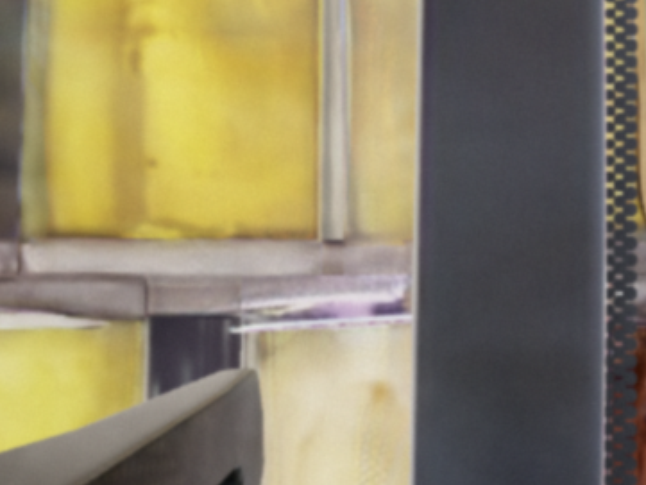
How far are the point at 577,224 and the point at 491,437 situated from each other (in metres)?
0.039

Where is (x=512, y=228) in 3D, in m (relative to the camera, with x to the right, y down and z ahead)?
(0.032, -0.002, 0.128)

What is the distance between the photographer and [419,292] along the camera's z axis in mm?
129

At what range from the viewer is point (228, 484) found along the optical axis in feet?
0.298

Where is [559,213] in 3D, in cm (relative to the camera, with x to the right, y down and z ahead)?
(4.0, -0.5, 12.7)

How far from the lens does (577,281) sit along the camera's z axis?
12.5 cm

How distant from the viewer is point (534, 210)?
12.8 centimetres

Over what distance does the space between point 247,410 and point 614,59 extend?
0.381ft

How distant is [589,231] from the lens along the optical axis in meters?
0.126

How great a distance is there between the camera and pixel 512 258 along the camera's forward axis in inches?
5.01

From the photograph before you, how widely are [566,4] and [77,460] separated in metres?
0.112

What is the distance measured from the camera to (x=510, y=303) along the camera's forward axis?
0.127 m

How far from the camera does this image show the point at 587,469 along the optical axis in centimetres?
12.3

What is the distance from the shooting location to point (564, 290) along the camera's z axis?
0.411ft

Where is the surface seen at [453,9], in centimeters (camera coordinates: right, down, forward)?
(2.3, -4.1, 13.5)
